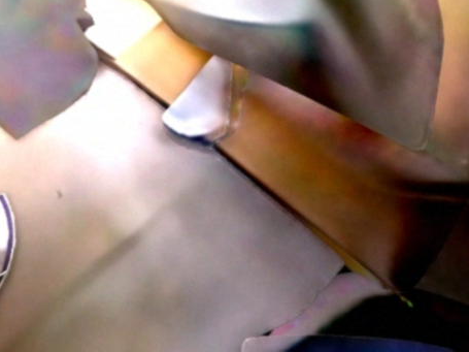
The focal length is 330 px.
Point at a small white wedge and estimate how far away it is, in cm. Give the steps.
Pixel: (211, 103)
Edges: (180, 141), (230, 82)
Apparent size = sqrt((230 - 180)^2 + (141 - 82)^2) = 77 px
Real size ≈ 14.3 cm
Depth = focal length * real size / apparent size = 330 * 14.3 / 77 = 61.3 cm
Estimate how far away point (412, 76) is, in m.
0.41
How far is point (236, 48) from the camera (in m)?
0.58
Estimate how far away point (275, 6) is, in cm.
49.5
